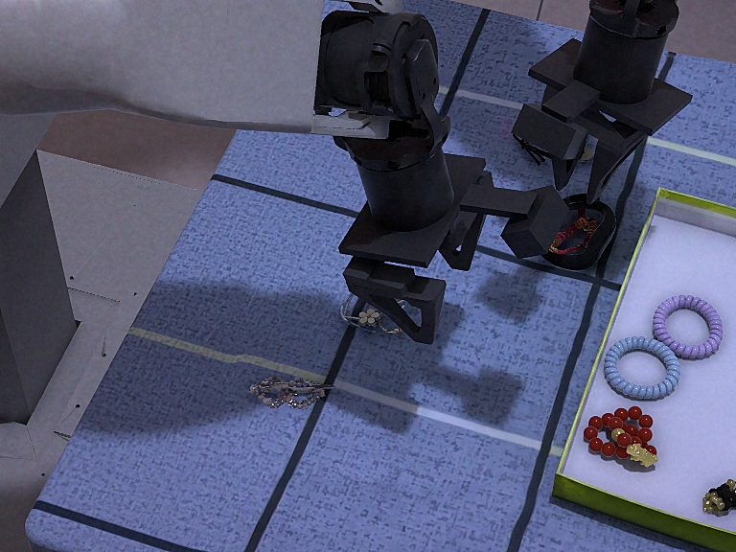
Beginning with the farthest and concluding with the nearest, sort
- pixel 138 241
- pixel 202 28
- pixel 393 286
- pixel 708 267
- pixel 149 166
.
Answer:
pixel 149 166 > pixel 138 241 > pixel 708 267 > pixel 393 286 > pixel 202 28

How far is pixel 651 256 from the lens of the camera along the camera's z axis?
1251 mm

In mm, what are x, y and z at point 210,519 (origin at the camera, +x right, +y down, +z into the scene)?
(-109, 169, 1103)

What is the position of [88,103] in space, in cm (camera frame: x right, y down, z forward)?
(-16.3, -10.1, 93.0)

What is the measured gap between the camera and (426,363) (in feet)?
3.901

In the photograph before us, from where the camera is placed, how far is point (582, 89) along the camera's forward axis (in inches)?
43.57

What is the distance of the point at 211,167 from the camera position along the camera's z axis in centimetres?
195.0

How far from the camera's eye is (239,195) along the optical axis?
50.60 inches

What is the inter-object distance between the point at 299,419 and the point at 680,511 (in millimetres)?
278

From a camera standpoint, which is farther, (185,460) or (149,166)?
(149,166)

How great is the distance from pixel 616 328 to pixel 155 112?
44.3cm

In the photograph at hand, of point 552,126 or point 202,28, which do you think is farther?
point 552,126

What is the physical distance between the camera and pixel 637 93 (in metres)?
1.126

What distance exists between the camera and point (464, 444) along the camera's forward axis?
1.146 metres

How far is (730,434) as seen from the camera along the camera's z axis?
1150 millimetres

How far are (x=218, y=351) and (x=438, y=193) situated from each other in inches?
9.58

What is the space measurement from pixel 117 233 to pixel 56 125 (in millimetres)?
463
